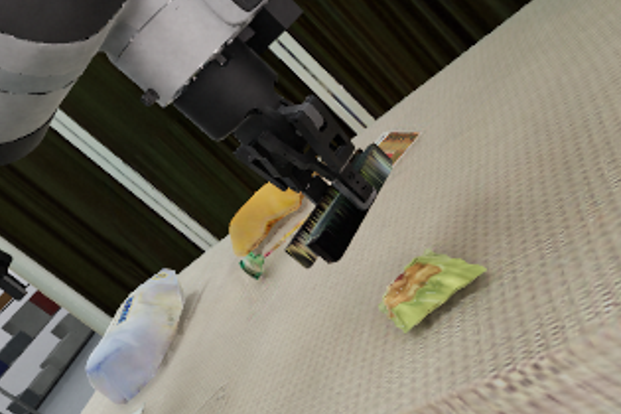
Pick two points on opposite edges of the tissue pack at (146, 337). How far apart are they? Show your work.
Physical size ~ 11.0 cm
Opposite edges: (114, 318), (167, 350)
Size in pixels = sqrt((167 - 114)**2 + (350 - 318)**2) = 62 px
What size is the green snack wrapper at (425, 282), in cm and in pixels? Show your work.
Physical size ~ 7.4 cm
Opposite edges: (386, 313), (457, 258)
Size in pixels = sqrt((457 - 386)**2 + (313 - 258)**2) = 90 px
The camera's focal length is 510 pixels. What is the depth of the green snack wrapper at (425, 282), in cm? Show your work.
Distance = focal length * physical size / size in pixels = 510 * 7.4 / 90 = 41.9 cm
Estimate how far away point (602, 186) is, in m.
0.363
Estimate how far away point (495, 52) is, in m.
0.724
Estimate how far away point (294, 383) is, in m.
0.479
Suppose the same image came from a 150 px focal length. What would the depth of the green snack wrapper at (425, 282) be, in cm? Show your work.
Distance = focal length * physical size / size in pixels = 150 * 7.4 / 90 = 12.3 cm
